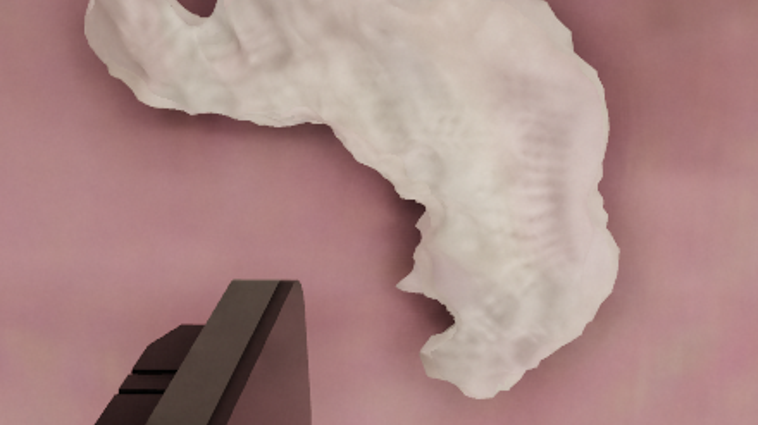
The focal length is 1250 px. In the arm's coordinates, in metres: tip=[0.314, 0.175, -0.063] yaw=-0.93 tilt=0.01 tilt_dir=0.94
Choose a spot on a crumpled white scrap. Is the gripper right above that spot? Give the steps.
Crumpled white scrap: at (502, 83)
Spot straight below the gripper: (562, 293)
Gap right in the image ≈ -0.007 m
Gap up in the image ≈ 0.027 m
Image right, in the arm's axes = (cos(yaw), sin(yaw)) = (cos(-0.93), sin(-0.93)) = (0.598, -0.802)
Image up, in the arm's axes = (-sin(yaw), cos(yaw)) = (0.802, 0.598)
Move = gap right × image right + gap up × image up = -0.007 × (0.598, -0.802) + 0.027 × (0.802, 0.598) = (0.017, 0.022) m
New position = tip + move = (0.314, 0.175) + (0.017, 0.022) = (0.331, 0.197) m
Distance to move = √(0.017² + 0.022²) = 0.028 m
Lined up (within 0.02 m)? 0.028 ≥ 0.02, so no
